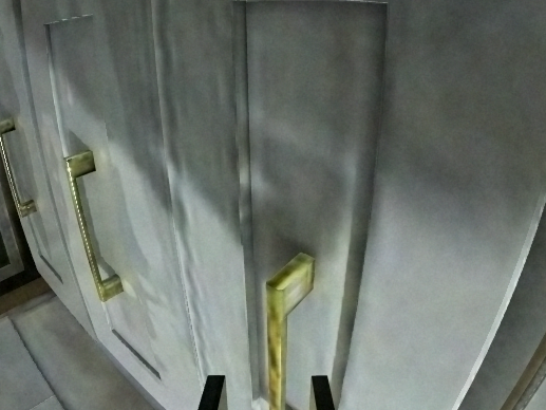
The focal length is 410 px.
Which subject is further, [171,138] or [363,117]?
[171,138]

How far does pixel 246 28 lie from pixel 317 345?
0.159 meters

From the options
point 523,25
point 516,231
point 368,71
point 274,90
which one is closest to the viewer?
point 523,25

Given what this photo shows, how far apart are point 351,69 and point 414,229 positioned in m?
0.060

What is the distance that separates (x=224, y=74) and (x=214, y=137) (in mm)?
32

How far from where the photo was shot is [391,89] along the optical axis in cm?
12.2

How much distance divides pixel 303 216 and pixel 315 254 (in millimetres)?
19

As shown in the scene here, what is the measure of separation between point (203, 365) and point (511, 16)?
0.982 ft

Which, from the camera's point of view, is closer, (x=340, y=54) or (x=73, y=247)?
(x=340, y=54)

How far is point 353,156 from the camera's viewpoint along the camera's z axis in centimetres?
15.2

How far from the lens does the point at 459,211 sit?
0.121 metres

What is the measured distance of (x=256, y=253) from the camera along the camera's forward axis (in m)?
0.214

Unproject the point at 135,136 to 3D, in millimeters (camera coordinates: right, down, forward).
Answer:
(-88, -44, 251)

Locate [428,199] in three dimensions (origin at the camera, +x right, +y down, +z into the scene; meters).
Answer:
(0.050, -0.002, 0.127)

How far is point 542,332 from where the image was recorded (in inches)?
5.38

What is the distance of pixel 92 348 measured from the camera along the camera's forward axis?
0.651 meters

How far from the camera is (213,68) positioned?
0.566 ft

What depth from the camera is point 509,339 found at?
149 mm

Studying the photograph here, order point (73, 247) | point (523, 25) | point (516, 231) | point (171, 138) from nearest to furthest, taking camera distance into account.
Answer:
point (523, 25) → point (516, 231) → point (171, 138) → point (73, 247)

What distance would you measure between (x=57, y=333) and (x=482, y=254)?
2.514ft

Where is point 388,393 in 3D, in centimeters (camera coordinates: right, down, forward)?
(5.4, 8.7, 17.2)

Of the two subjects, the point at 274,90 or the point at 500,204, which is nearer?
the point at 500,204

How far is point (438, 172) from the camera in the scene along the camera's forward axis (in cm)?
12.2
